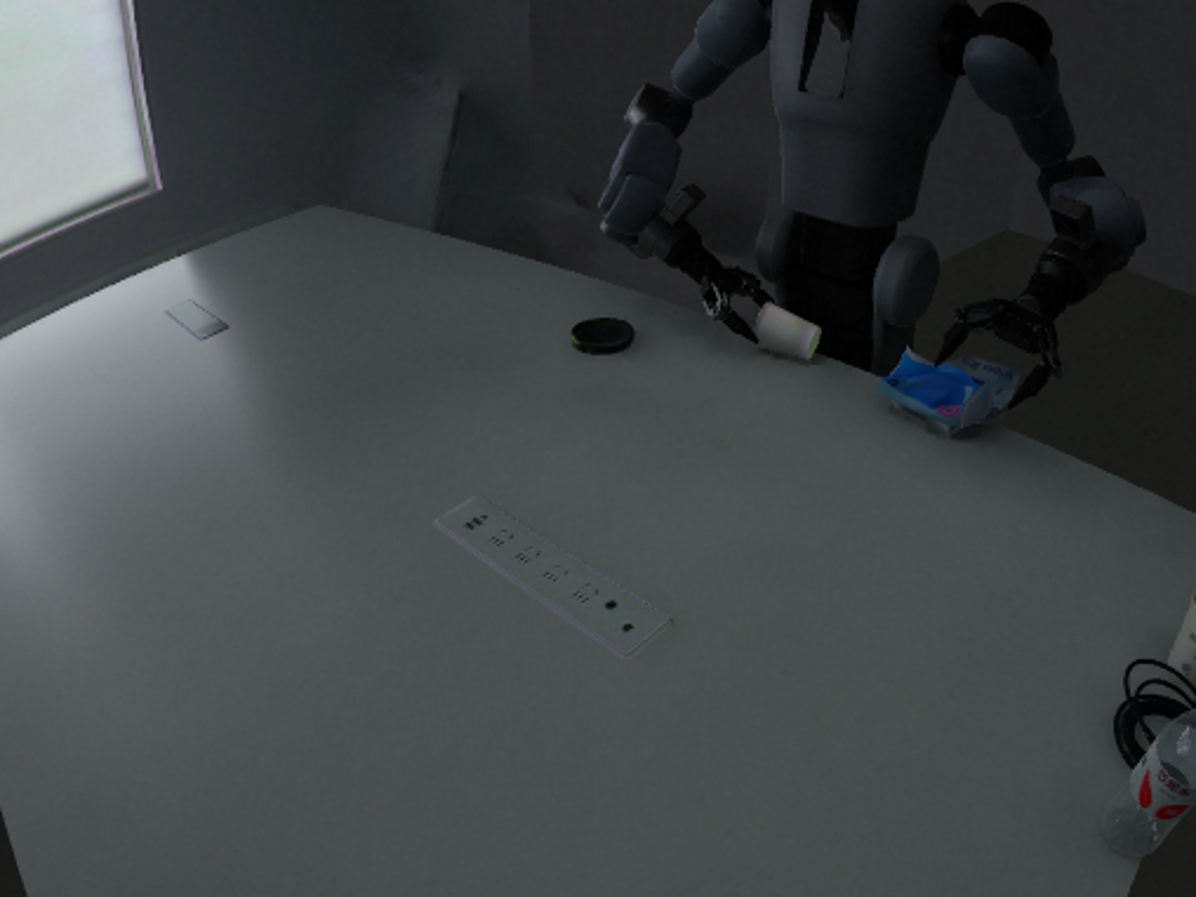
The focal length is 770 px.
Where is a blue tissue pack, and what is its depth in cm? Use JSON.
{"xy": [952, 389], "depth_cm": 95.0}
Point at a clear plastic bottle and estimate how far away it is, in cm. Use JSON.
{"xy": [1166, 801], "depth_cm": 45.0}
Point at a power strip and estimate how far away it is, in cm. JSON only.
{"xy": [488, 523], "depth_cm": 80.2}
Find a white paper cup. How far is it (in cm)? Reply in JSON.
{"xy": [1194, 650], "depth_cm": 61.2}
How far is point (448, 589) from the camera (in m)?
0.73
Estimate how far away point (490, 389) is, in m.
1.04
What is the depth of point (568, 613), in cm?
70.3
